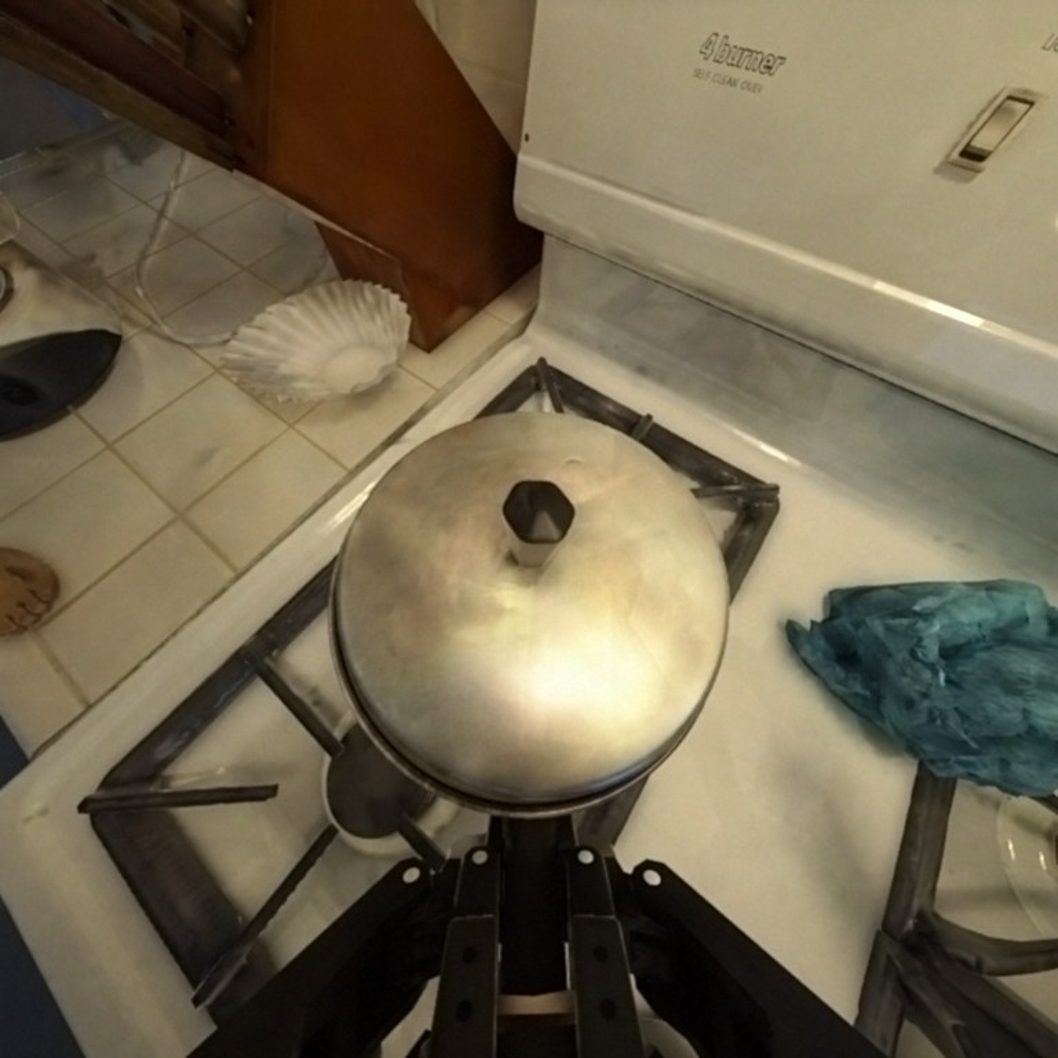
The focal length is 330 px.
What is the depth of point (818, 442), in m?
0.280
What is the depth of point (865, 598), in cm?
22.0
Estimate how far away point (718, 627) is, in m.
0.117
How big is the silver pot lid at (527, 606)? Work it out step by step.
Real span ≈ 14.3 cm
Opposite edges: (336, 606), (729, 606)
Span in pixels = 729 - 336 = 393 px
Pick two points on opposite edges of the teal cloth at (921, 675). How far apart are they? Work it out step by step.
Real span ≈ 10.2 cm
Opposite edges: (921, 581), (921, 759)
Span in pixels = 759 - 581 = 178 px
